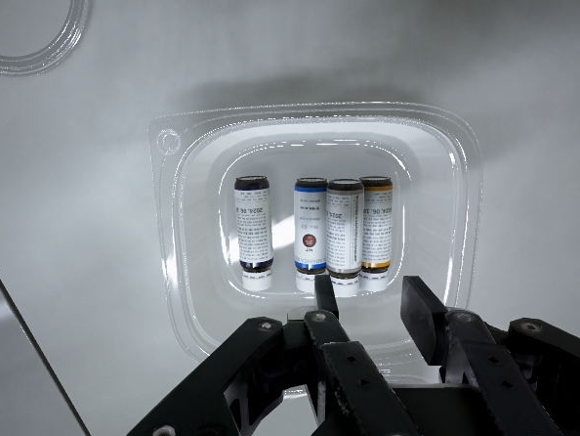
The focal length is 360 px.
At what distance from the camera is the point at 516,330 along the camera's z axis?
11.4 centimetres

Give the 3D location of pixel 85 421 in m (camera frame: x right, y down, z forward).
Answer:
(-0.185, 0.184, 0.320)

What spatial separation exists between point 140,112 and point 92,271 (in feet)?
0.429

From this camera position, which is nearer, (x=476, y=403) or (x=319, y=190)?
(x=476, y=403)

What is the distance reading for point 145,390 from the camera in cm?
30.9

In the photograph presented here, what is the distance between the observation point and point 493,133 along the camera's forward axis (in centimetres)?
24.8

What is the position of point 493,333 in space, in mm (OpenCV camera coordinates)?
(68, 39, 121)

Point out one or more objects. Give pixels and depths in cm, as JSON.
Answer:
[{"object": "white bottle", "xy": [315, 228], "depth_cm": 23.8}]

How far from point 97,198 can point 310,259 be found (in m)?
0.166

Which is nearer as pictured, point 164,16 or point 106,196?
point 164,16

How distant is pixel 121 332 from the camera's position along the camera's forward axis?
295 mm

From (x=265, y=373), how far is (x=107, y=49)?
234 millimetres

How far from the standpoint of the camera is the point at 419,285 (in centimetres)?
15.3

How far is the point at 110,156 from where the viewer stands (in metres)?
0.257

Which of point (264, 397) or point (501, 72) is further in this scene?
point (501, 72)

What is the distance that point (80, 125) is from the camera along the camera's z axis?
9.91 inches

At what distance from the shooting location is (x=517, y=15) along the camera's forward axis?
22.9 centimetres

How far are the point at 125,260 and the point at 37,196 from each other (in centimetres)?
7.9
